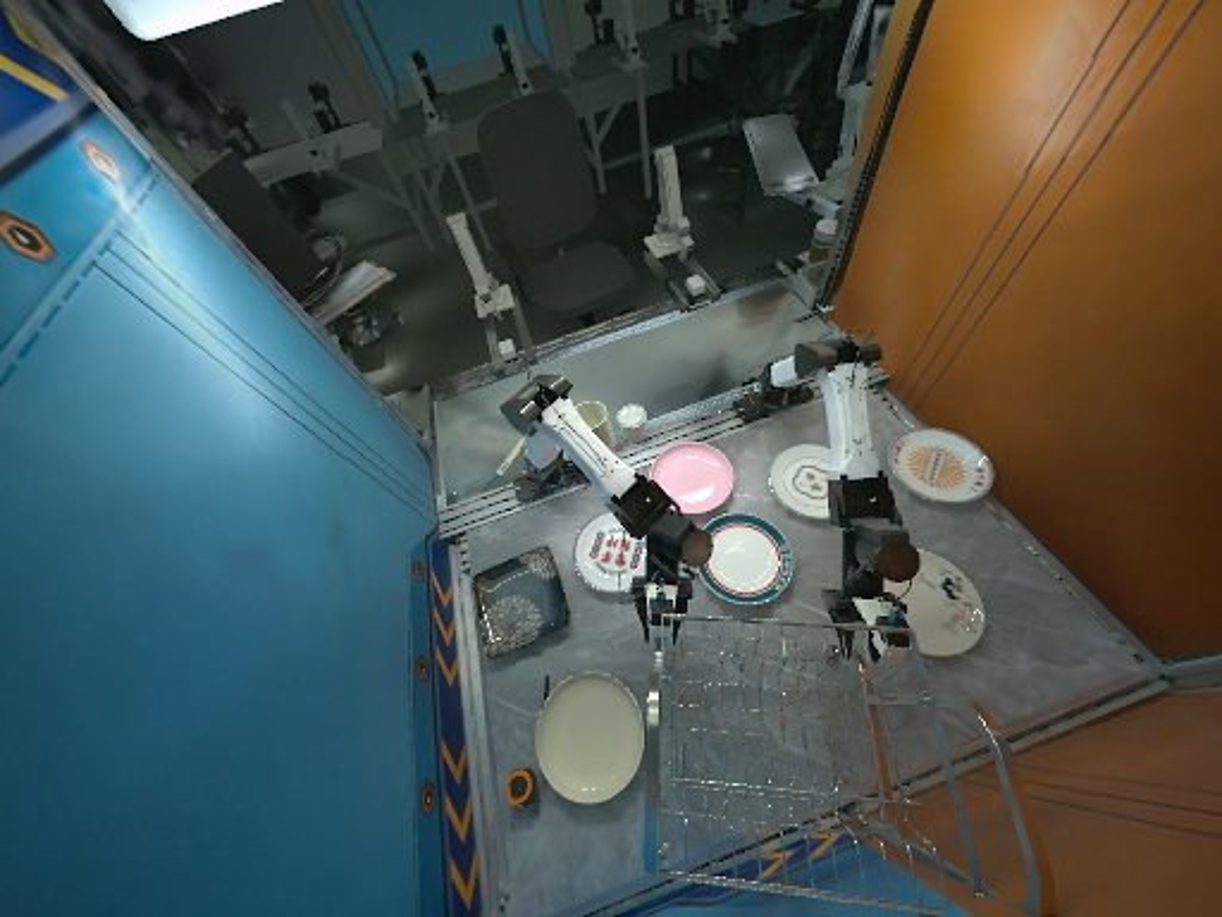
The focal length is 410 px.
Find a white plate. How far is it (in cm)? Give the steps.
Location: (738, 569)
Opposite edges: (744, 514), (744, 604)
Size in the image = 604 - 514 = 90 px
Actual size ≈ 19.3 cm
Distance = focal length · actual size / size in the image = 410 · 19.3 / 90 = 87.9 cm
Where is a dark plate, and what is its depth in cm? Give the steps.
Location: (504, 614)
Opposite edges: (477, 615), (563, 587)
Size in the image = √((563 - 477)² + (615 - 587)²) = 90 px
Actual size ≈ 19.5 cm
Distance = focal length · actual size / size in the image = 410 · 19.5 / 90 = 88.8 cm
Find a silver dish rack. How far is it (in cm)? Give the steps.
Location: (1013, 779)
Opposite edges: (646, 755), (1021, 777)
Size in the image = √((1021 - 646)² + (777 - 755)²) = 376 px
Actual size ≈ 32.3 cm
Distance = focal length · actual size / size in the image = 410 · 32.3 / 376 = 35.2 cm
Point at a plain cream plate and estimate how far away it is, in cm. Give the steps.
Location: (574, 741)
Opposite edges: (534, 737), (643, 737)
Size in the image = 643 - 534 = 109 px
Actual size ≈ 20.0 cm
Distance = focal length · actual size / size in the image = 410 · 20.0 / 109 = 75.2 cm
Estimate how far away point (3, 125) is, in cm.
40.2
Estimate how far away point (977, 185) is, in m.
0.74
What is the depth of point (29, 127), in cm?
42.5
